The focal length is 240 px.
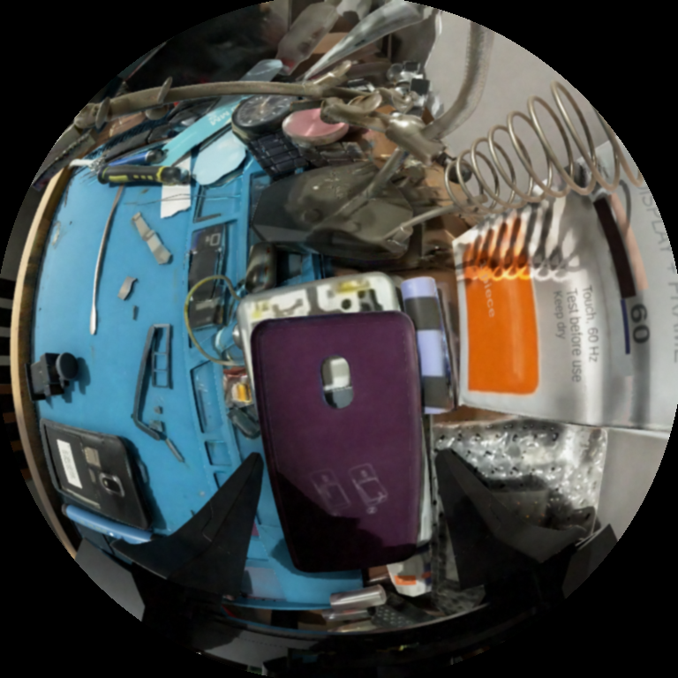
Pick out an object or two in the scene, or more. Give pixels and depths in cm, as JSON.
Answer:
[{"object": "purple phone back cover", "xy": [354, 453], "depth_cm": 10.0}, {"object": "small gray block", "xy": [239, 419], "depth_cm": 11.1}, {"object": "black phone", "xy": [110, 468], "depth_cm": 9.1}]

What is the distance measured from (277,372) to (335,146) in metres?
0.134

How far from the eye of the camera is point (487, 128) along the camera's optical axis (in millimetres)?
81

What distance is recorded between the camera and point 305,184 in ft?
0.369

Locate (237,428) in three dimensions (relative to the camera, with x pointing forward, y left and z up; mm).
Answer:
(114, 55, -48)

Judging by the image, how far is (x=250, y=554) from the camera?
4.17 inches

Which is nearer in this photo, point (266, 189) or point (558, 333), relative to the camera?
point (558, 333)

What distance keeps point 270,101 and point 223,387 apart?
193 millimetres

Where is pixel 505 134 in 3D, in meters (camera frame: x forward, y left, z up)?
(0.072, -0.091, 0.112)

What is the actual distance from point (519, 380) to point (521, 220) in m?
0.063

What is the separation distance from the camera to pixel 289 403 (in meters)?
0.100

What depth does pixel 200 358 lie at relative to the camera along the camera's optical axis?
11.4 cm

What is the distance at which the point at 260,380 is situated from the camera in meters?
0.099

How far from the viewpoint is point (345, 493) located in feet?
0.324

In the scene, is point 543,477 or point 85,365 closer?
point 543,477

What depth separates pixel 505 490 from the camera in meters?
0.076

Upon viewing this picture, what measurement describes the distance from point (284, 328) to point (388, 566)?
0.534 ft

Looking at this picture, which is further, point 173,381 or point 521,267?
point 173,381
